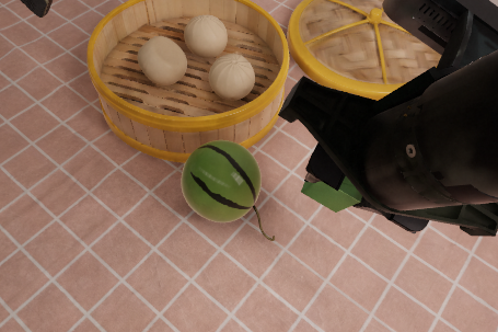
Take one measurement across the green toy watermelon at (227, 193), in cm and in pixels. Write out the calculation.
Physical span ≈ 6.7 cm
Edges: (187, 202), (260, 187)
Span in the image = sqrt((260 - 187)^2 + (202 - 187)^2) = 75 px
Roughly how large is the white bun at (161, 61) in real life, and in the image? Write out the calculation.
Physical span ≈ 5.1 cm
Edges: (147, 76), (178, 45)
Span in the image = sqrt((178 - 147)^2 + (76 - 45)^2) = 44 px
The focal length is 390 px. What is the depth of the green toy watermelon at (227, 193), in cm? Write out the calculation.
Distance = focal length * physical span / span in the image = 390 * 6.7 / 75 = 34.8 cm
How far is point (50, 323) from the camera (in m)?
0.33
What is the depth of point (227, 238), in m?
0.38
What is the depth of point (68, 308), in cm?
33.3
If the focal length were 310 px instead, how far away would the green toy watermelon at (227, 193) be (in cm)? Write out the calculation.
Distance = focal length * physical span / span in the image = 310 * 6.7 / 75 = 27.7 cm
